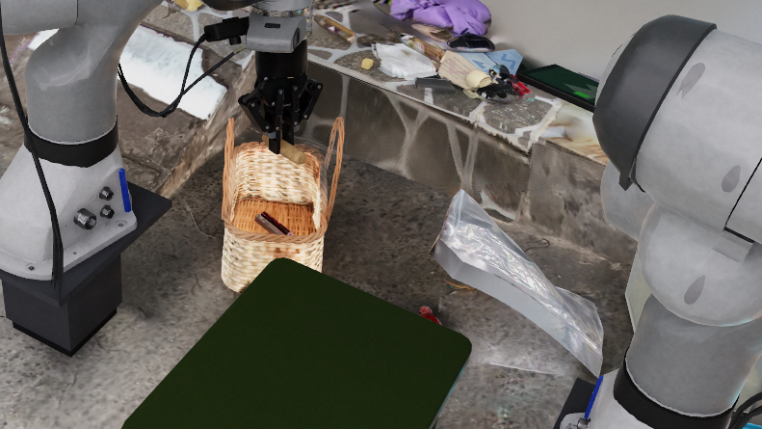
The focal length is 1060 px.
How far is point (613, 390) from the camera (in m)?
1.08
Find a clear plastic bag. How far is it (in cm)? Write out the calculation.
Location: (469, 249)
Opposite edges: (443, 221), (603, 359)
Apparent size = sqrt((603 - 443)^2 + (359 - 221)^2) = 211 px
Physical size ≈ 28.8 cm
Depth = focal length * physical size / apparent size = 1060 * 28.8 / 211 = 144.7 cm
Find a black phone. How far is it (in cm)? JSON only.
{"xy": [562, 77], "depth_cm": 178.6}
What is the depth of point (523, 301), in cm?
144.2
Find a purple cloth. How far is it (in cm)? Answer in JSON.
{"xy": [464, 12], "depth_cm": 188.7}
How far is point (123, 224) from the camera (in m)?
1.38
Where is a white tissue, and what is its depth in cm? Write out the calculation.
Location: (392, 58)
Opposite edges: (378, 59), (429, 59)
Apparent size = 429 - 378 = 51 px
Physical size ≈ 8.9 cm
Depth = focal length * physical size / apparent size = 1060 * 8.9 / 51 = 185.0 cm
